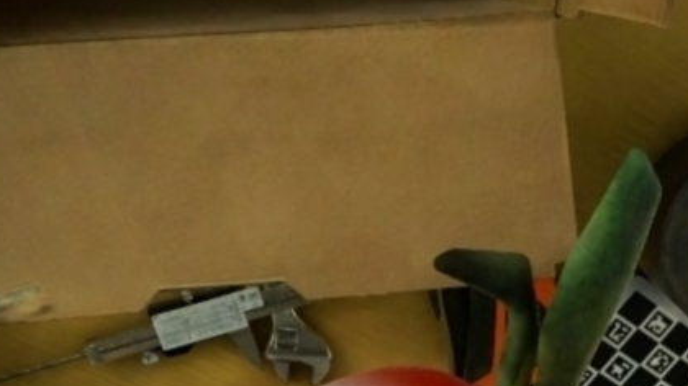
1. Less than 30 centimetres between the lens and the silver caliper located at (171, 329)?
no
2. Which one is closer to the lens, the spot at (82, 87) or the silver wrench located at (284, 352), in this image?
the spot at (82, 87)
3. Camera distance of the spot at (597, 229)? Say it as you would aloud.
twenty-four centimetres
4. Does the spot at (321, 193) fall at a range of less than 50 centimetres from the camera?
yes
5. Find the distance between the spot at (10, 164) and the camera. Say it as you would aloud.
twenty-eight centimetres
6. Give me the direct distance from the silver wrench located at (284, 352) to the silver caliper located at (171, 329). Say it as you would aloud.
seven centimetres
7. How far does the camera sit from the spot at (421, 187)? Say it as you would aloud.
twenty-nine centimetres
8. What's the depth to the spot at (651, 267)? Say it as you would aloud.
fifty-five centimetres
